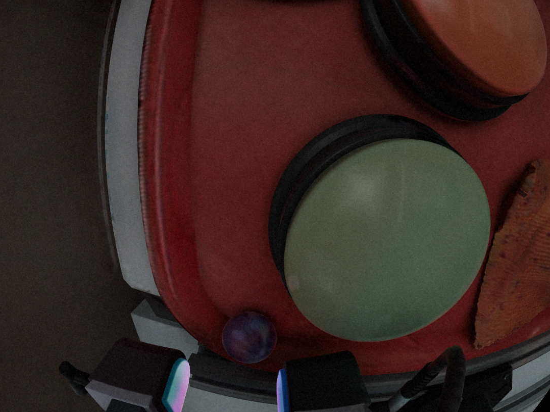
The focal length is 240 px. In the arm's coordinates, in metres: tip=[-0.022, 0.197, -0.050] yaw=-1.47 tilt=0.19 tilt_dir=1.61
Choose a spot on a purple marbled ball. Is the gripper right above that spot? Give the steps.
Purple marbled ball: pixel (252, 338)
Where the gripper would land: (236, 351)
Offset right in the picture ≈ 0.007 m
Offset up in the picture ≈ 0.006 m
Picture right, in the arm's axes = (cos(yaw), sin(yaw)) = (cos(-1.47), sin(-1.47)) = (0.101, -0.995)
Picture up, in the arm's axes = (-sin(yaw), cos(yaw)) = (0.995, 0.101)
Move = offset right × picture right + offset up × picture up = 0.007 × (0.101, -0.995) + 0.006 × (0.995, 0.101) = (0.007, -0.006) m
Goal = tip + move = (-0.022, 0.197) + (0.007, -0.006) = (-0.015, 0.191) m
Distance to move = √(0.007² + (-0.006)²) = 0.009 m
Lined up (within 0.02 m)? 0.009 < 0.02, so yes
